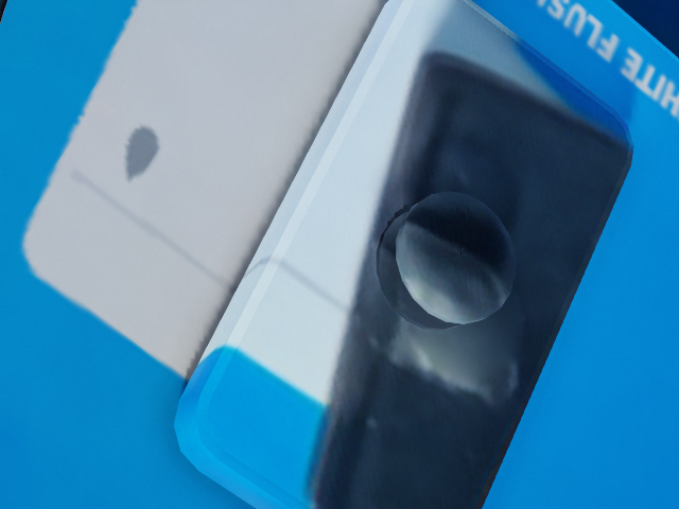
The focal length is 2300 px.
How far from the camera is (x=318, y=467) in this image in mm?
627

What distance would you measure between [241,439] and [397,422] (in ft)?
0.16

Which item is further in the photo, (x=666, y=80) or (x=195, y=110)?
(x=666, y=80)

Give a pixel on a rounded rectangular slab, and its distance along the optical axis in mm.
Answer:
(363,274), 650 mm

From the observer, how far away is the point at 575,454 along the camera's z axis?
27.20 inches

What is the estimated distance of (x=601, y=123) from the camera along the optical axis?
0.70 meters

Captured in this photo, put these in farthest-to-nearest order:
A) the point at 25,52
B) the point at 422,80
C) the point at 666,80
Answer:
the point at 666,80
the point at 422,80
the point at 25,52

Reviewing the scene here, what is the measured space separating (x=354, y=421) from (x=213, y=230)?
0.07 meters

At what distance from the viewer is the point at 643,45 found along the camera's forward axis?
2.438ft

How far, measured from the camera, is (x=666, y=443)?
708 mm

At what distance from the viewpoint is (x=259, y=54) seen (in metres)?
0.67

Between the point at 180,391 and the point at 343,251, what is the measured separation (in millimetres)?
61

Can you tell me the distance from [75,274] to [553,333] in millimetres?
145

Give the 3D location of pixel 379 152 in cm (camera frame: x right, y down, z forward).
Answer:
(1.1, -2.9, 66.2)

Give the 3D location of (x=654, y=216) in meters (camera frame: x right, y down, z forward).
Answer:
(0.099, -0.012, 0.728)

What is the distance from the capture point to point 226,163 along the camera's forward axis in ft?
2.15

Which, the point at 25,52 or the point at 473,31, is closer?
the point at 25,52

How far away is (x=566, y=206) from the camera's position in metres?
0.69
